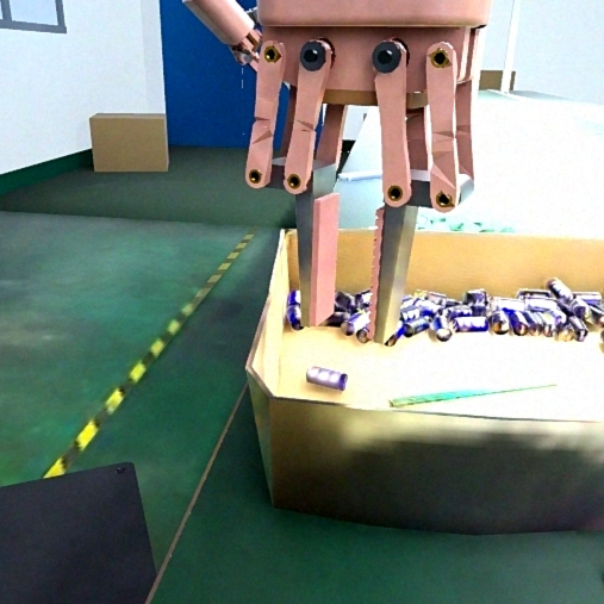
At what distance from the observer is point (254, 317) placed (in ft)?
6.877

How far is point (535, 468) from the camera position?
0.585 ft

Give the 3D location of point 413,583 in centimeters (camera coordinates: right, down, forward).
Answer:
(3.3, 8.2, 17.5)

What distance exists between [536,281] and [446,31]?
20.3 centimetres

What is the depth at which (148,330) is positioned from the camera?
1975mm

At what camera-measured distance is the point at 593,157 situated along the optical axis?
3.412ft

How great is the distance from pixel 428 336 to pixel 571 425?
0.513 feet

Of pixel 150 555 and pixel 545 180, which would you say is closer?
pixel 150 555

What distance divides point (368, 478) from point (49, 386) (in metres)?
1.618

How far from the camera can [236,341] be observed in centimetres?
191.6

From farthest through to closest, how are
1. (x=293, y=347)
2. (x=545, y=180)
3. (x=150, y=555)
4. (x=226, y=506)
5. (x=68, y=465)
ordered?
(x=68, y=465), (x=545, y=180), (x=150, y=555), (x=293, y=347), (x=226, y=506)

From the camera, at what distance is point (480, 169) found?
2.840ft

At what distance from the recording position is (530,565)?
0.182m

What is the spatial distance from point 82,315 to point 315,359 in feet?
6.367

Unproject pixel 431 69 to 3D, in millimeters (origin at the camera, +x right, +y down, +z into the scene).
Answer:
(44, -78, 202)

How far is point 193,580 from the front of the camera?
17.4 centimetres

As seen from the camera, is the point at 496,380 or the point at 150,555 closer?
the point at 496,380
